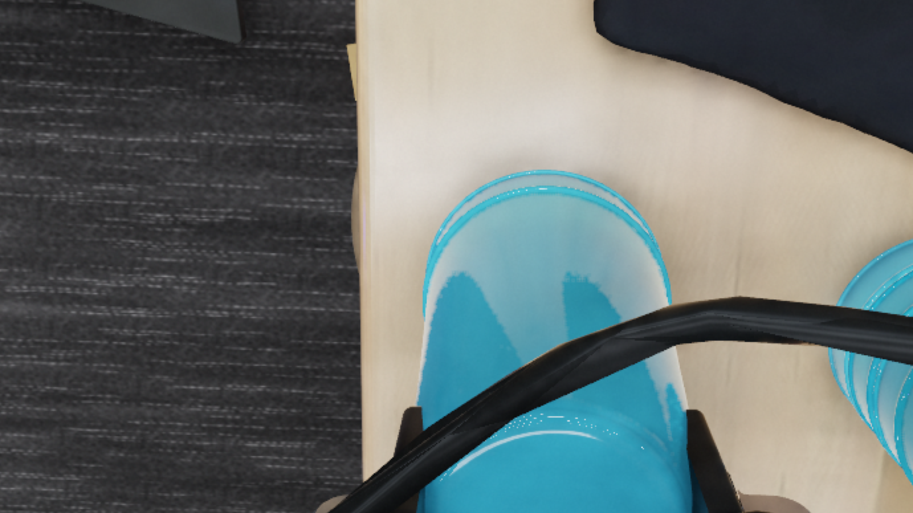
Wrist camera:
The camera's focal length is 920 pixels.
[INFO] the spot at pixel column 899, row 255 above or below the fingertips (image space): above
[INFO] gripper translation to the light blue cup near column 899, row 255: right by 118 mm; up by 3 mm; forward by 105 mm
